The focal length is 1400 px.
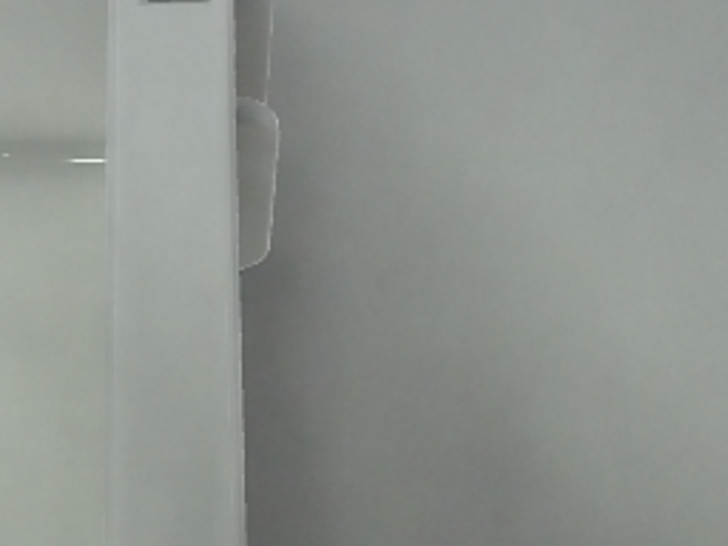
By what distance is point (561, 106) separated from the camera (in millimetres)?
202

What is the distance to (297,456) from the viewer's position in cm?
17.9

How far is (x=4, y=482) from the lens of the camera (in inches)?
6.73

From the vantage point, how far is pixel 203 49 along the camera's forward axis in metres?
0.109

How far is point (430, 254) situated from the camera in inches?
7.55

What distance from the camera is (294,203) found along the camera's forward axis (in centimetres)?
19.3

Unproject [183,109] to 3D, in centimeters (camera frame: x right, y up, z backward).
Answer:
(-1.4, 1.2, -10.7)

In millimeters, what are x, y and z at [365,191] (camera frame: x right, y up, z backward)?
(0, 11, -194)

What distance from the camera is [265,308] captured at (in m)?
0.186

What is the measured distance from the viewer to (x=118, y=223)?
0.103m

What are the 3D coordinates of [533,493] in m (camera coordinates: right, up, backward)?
(0.021, -0.028, -0.180)

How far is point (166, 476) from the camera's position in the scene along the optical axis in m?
0.096
